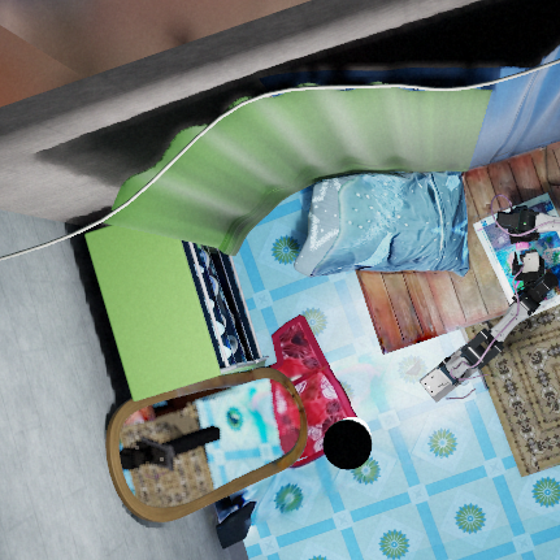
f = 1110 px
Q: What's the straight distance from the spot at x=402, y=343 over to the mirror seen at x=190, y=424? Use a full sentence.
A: As the crow flies, the spot at x=402, y=343 to the mirror seen at x=190, y=424 is 0.82 m.
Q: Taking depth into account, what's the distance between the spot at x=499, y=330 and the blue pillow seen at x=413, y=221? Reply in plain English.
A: Straight-line distance, the spot at x=499, y=330 to the blue pillow seen at x=413, y=221: 0.55 m.
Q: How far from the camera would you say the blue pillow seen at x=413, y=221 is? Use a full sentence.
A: The distance between the lens and the blue pillow seen at x=413, y=221 is 3.95 m.
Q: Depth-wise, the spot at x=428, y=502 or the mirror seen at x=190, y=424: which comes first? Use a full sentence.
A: Depth-wise, of the spot at x=428, y=502 and the mirror seen at x=190, y=424, the nearer is the mirror seen at x=190, y=424.
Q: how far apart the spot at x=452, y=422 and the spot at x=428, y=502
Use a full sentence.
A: The vector from the spot at x=452, y=422 to the spot at x=428, y=502 has a length of 0.32 m.
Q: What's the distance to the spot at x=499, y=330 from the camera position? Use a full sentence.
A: Seen from the camera, the spot at x=499, y=330 lies at a depth of 3.63 m.
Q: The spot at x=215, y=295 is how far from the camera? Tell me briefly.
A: The depth at the spot at x=215, y=295 is 3.81 m.
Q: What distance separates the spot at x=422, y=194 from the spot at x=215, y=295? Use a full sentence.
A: The 3D distance between the spot at x=422, y=194 and the spot at x=215, y=295 comes to 0.83 m.
